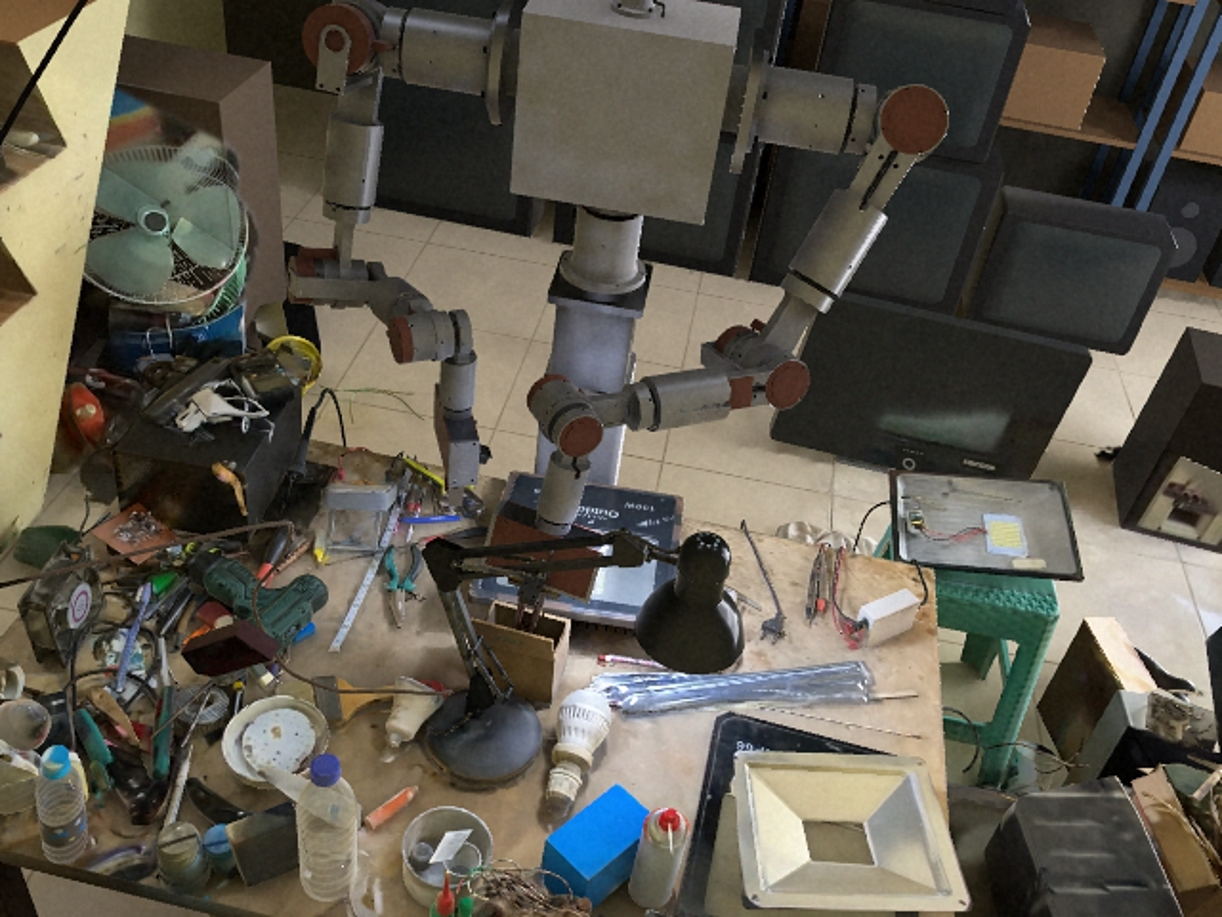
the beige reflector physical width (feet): 0.9
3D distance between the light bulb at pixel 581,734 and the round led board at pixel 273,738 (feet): 1.3
